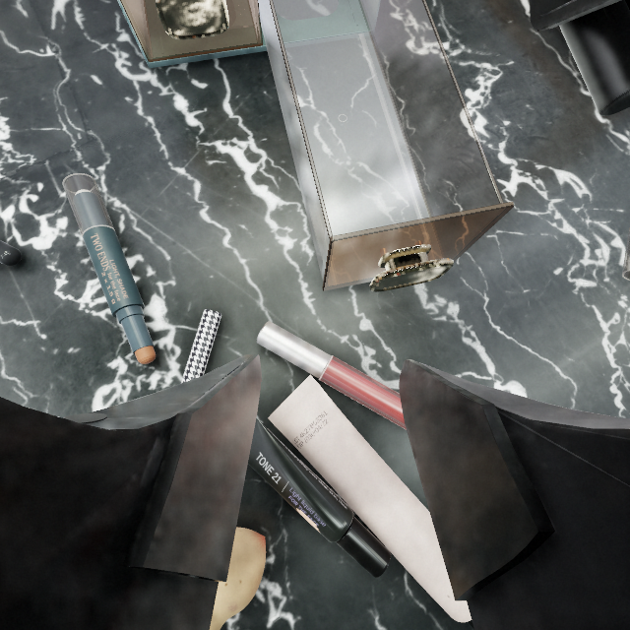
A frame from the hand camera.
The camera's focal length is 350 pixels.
<question>34 centimeters — is the red lip gloss located at (357,386) closer than that to the camera?
A: Yes
B: No</question>
<answer>A: Yes</answer>
<question>15 centimeters — is the teal makeup stick located at (112,260) closer than that to the camera?
A: No
B: Yes</question>
<answer>A: No</answer>
<question>40 centimeters — is the houndstooth makeup tube located at (205,342) closer than that to the camera?
A: No
B: Yes</question>
<answer>B: Yes</answer>
<question>7.4 centimeters — is the small black tube located at (298,478) closer than that to the camera?
A: Yes
B: No</question>
<answer>B: No</answer>
<question>30 centimeters — is the pink cream tube located at (414,536) closer than that to the camera?
A: Yes
B: No</question>
<answer>A: Yes</answer>
<question>10 centimeters — is the spot at (451,276) closer than that to the camera?
A: No
B: Yes</question>
<answer>A: No</answer>
<question>Give me the range from the camera to the spot at (214,613).
A: 9.9 centimeters
B: 20.7 centimeters
C: 14.3 centimeters
D: 6.9 centimeters</question>
<answer>C: 14.3 centimeters</answer>
<question>How far from the camera would you say the drawer box located at (368,164) is?
A: 15.1 centimeters
B: 10.2 centimeters
C: 33.3 centimeters
D: 22.5 centimeters</question>
<answer>D: 22.5 centimeters</answer>
